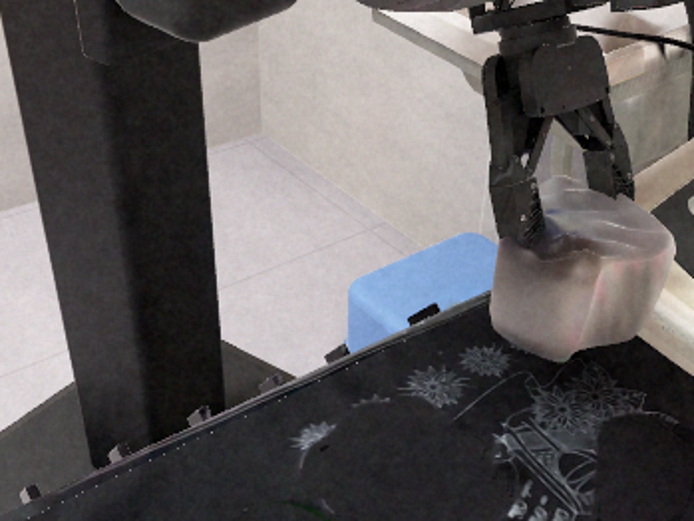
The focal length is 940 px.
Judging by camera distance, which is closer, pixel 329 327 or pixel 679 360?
pixel 679 360

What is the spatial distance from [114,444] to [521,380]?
82.1 centimetres

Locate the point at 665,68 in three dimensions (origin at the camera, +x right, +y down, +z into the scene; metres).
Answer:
(0.474, -0.286, 1.381)

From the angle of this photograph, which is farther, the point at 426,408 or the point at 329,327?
the point at 329,327

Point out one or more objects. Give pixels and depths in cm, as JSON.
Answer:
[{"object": "translucent whitish bag", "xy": [627, 263], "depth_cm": 65.8}]

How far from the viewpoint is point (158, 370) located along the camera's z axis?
1261 mm

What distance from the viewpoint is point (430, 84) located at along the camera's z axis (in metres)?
2.184

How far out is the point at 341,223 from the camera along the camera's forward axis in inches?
98.87

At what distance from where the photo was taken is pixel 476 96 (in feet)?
6.787

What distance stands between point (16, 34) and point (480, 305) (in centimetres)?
60.0

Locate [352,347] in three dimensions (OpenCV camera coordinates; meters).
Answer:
(0.014, 0.188, 2.044)

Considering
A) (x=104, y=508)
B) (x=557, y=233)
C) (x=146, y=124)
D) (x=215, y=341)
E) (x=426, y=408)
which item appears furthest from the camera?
(x=215, y=341)

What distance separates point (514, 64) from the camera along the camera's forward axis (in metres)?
0.665

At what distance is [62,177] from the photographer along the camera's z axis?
114.1 cm

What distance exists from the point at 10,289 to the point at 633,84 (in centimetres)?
152.7

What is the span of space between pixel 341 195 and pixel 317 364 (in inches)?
27.87

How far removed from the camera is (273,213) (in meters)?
2.544

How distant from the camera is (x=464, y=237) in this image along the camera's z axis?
7.033 feet
